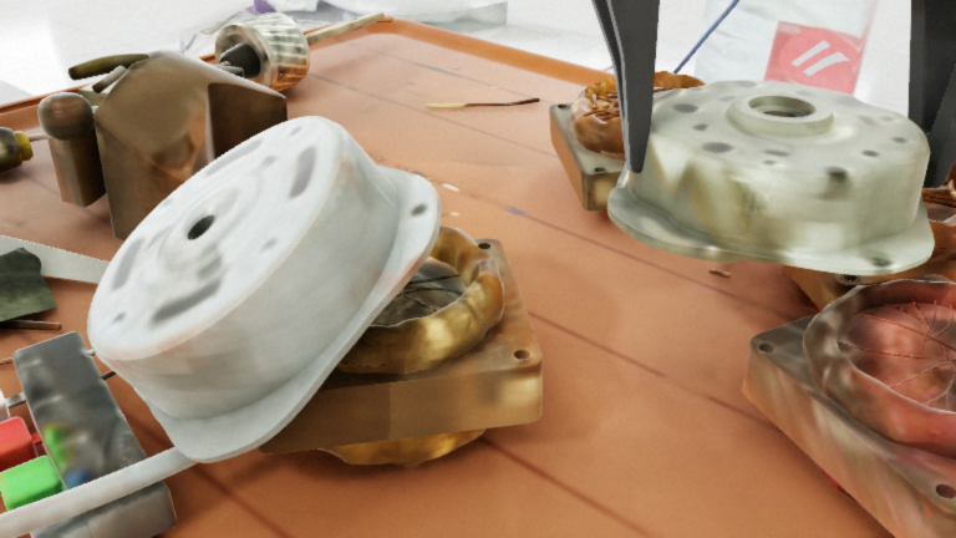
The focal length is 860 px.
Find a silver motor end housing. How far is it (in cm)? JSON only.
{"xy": [700, 198], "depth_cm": 22.0}
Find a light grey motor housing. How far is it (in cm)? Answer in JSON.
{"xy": [262, 235], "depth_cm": 19.7}
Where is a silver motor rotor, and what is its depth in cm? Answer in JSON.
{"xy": [276, 65], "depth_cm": 45.8}
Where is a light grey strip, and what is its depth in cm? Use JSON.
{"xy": [55, 503], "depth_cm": 19.3}
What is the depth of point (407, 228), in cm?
21.4
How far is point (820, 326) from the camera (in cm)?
23.7
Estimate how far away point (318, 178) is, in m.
0.201
